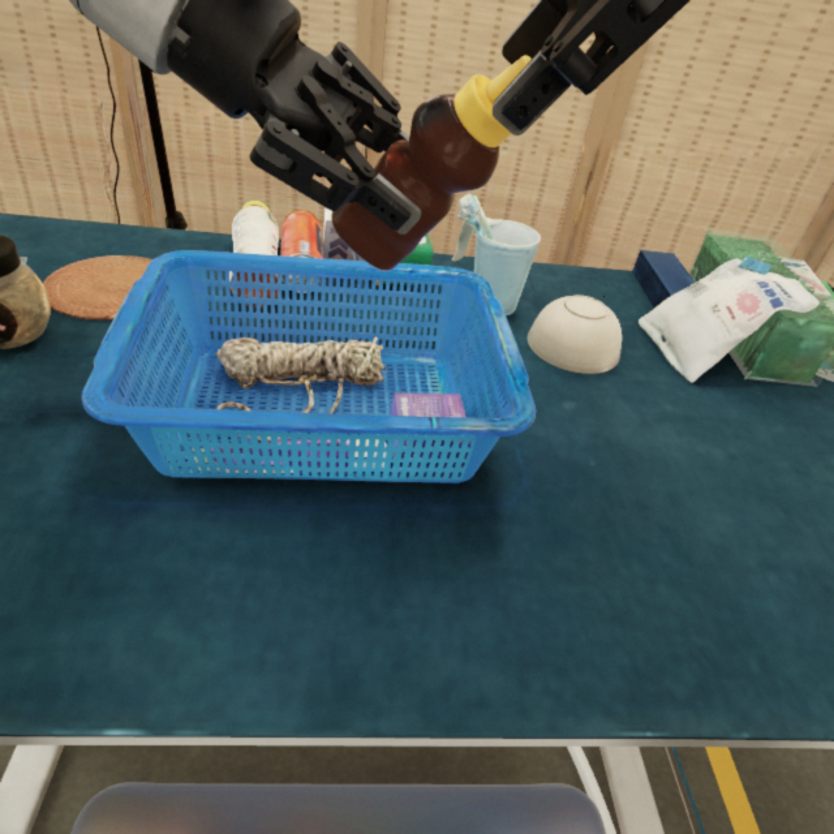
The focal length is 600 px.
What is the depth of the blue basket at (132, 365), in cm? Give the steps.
True span ~ 35.1 cm
Opposite edges: (94, 361), (526, 370)
Apparent span = sqrt((526 - 94)**2 + (370 - 361)**2) = 432 px
Depth = focal length * true span / apparent span = 600 * 35.1 / 432 = 48.8 cm
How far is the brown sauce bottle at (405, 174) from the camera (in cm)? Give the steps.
True span ~ 5.5 cm
Opposite edges: (385, 152), (444, 216)
Apparent span = sqrt((444 - 385)**2 + (216 - 152)**2) = 87 px
Depth = focal length * true span / apparent span = 600 * 5.5 / 87 = 37.9 cm
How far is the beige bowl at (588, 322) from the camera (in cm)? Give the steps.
True span ~ 11.1 cm
Opposite edges: (528, 334), (621, 334)
Apparent span = 621 - 528 = 93 px
Depth = focal length * true span / apparent span = 600 * 11.1 / 93 = 71.6 cm
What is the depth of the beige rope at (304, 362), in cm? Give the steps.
True span ~ 16.3 cm
Opposite edges: (221, 362), (381, 362)
Apparent span = 381 - 221 = 160 px
Depth = focal length * true span / apparent span = 600 * 16.3 / 160 = 61.1 cm
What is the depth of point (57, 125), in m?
1.331
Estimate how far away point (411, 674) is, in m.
0.413
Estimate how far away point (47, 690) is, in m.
0.379
